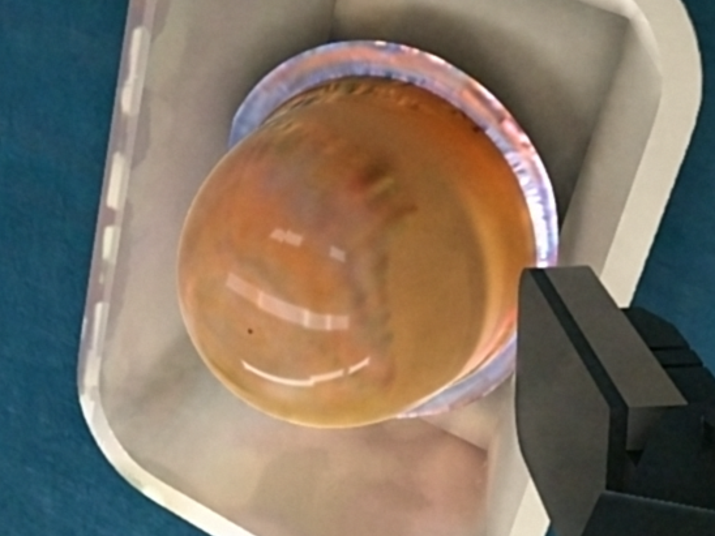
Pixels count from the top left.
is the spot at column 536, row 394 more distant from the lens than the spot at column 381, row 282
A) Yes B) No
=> B) No
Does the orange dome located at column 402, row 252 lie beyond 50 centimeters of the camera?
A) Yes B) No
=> B) No
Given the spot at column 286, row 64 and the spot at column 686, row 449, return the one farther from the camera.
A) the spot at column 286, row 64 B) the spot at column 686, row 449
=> A) the spot at column 286, row 64
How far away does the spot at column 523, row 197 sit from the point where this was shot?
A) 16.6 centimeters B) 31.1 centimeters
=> B) 31.1 centimeters
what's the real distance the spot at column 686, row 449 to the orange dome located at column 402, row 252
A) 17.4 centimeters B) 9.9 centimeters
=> A) 17.4 centimeters
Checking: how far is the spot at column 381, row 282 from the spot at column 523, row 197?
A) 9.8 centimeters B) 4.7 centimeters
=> B) 4.7 centimeters
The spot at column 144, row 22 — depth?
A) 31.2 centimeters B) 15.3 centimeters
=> A) 31.2 centimeters
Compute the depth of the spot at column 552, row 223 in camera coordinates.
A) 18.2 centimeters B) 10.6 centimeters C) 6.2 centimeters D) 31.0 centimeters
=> D) 31.0 centimeters
